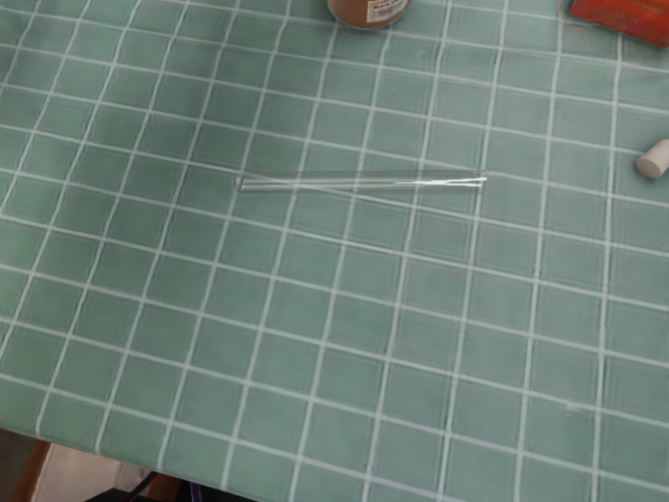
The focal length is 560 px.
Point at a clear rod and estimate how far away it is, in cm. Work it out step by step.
Pixel: (292, 181)
Edge pixels: (231, 184), (487, 182)
Apparent size = sqrt((487 - 231)^2 + (184 - 182)^2) = 256 px
Real size: about 19.5 cm
Distance from the camera = focal length * real size / apparent size = 560 * 19.5 / 256 = 42.7 cm
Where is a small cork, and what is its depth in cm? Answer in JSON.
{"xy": [648, 164], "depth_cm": 41.7}
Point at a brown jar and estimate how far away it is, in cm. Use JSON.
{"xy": [367, 4], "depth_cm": 45.7}
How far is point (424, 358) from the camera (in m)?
0.398
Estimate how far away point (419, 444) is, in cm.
37.9
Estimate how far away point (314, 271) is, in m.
0.426
